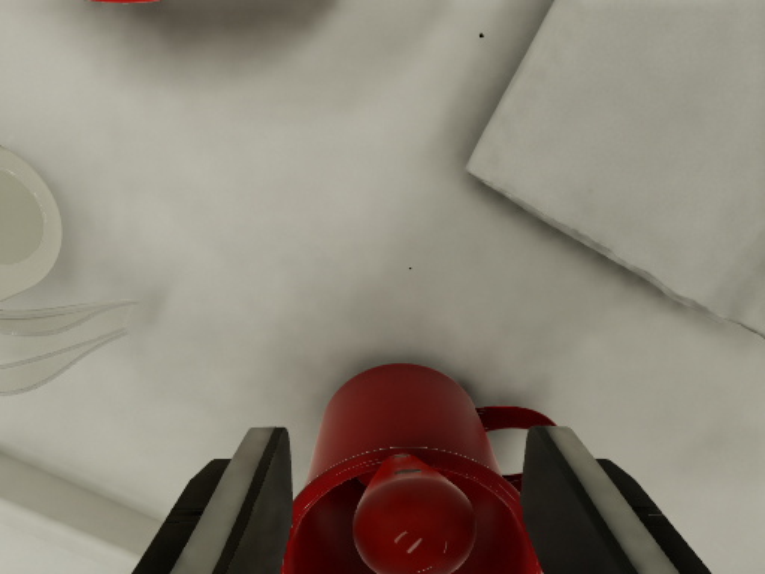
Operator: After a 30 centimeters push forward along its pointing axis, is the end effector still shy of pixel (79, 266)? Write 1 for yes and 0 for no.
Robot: 0
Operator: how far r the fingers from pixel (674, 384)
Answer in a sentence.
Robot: The separation between the fingertips and pixel (674, 384) measures 19.4 centimeters.
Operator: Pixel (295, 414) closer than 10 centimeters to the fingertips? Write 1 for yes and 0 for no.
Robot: 0
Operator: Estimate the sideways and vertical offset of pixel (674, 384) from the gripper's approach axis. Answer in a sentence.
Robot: To center pixel (674, 384) on the tool axis, the gripper moves 14.1 centimeters right and 4.9 centimeters down.
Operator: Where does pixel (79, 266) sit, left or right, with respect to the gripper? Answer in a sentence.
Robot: From the hand's current position, pixel (79, 266) is to the left.
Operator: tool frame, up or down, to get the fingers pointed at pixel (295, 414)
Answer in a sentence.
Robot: In the gripper's frame, the vertical direction toward pixel (295, 414) is down.
